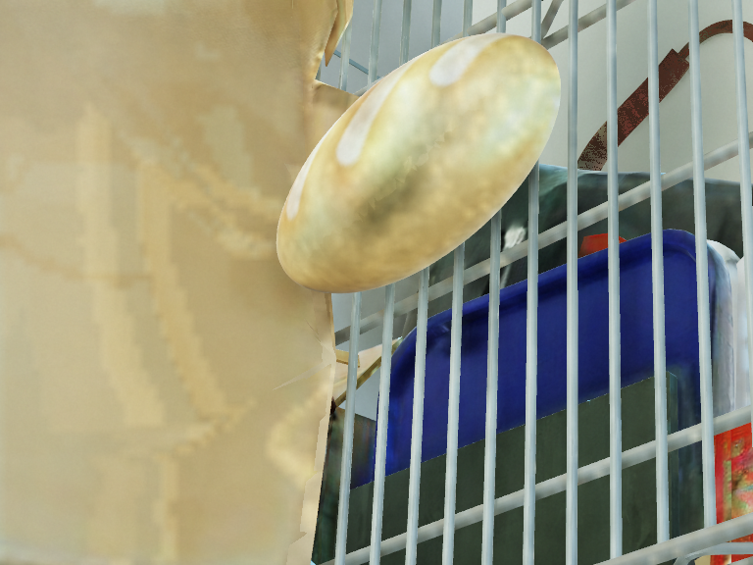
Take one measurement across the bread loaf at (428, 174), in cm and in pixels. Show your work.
True size ≈ 6.8 cm
Opposite edges: (355, 101), (481, 226)
Size in pixels = √((481 - 355)² + (226 - 101)²) = 177 px
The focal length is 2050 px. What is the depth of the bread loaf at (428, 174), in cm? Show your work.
Distance from the camera = focal length · true size / size in pixels = 2050 · 6.8 / 177 = 78.8 cm
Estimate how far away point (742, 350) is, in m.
1.258
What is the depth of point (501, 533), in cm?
129.1
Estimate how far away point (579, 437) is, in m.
1.272
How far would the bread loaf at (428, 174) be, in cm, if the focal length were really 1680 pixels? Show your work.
Distance from the camera = focal length · true size / size in pixels = 1680 · 6.8 / 177 = 64.5 cm
